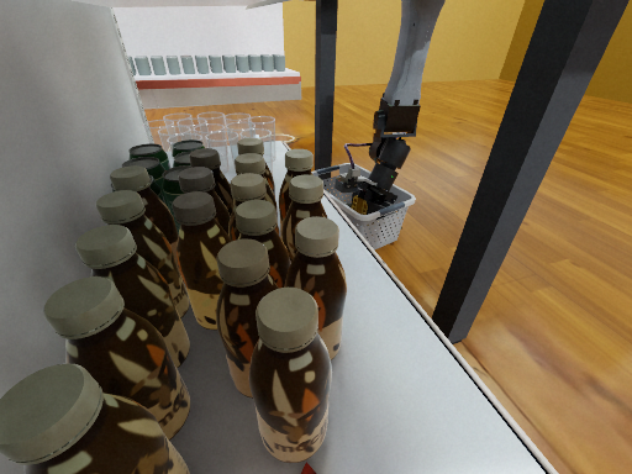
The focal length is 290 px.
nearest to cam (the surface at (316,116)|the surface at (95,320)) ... The surface at (95,320).
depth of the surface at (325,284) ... 241mm.
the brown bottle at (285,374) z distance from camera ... 171mm.
